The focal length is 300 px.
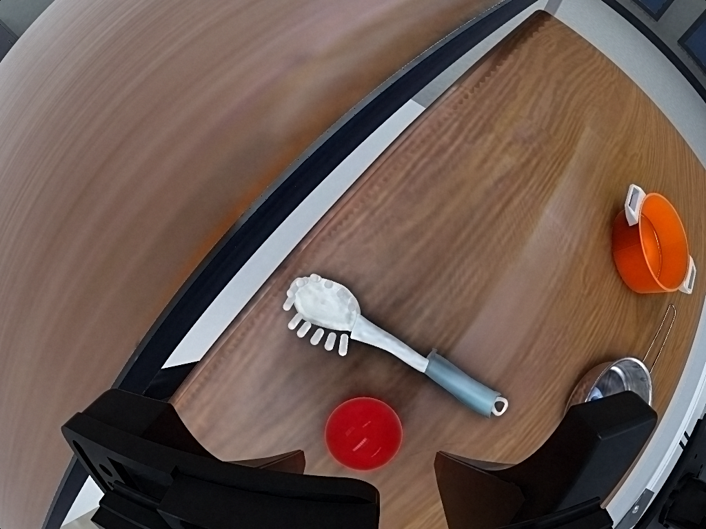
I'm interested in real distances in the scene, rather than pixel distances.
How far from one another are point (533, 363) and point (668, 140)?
365mm

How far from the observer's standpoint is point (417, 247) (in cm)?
20.2

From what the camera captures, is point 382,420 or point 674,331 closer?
point 382,420

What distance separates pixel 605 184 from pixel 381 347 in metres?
0.252

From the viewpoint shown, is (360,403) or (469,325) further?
(469,325)

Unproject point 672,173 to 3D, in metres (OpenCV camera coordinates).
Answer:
(0.387, -0.111, 0.208)

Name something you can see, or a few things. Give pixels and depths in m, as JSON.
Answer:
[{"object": "pasta server", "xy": [325, 308], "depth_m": 0.192}, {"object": "silver container", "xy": [608, 377], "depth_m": 0.176}, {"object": "orange pot", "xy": [662, 243], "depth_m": 0.185}, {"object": "red ball", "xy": [365, 443], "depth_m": 0.139}]

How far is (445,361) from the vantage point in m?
0.179

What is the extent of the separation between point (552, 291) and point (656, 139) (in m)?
0.284

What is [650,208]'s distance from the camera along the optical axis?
18.2 centimetres

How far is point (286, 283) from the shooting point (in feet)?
0.660

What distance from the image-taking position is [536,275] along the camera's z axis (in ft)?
0.642

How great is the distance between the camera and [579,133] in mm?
217

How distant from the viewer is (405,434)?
180 millimetres

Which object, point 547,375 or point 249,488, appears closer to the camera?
point 249,488

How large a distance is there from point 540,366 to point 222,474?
22.1cm

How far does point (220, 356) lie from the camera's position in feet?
0.635

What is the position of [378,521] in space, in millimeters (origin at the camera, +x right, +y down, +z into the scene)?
(4, 37, 32)
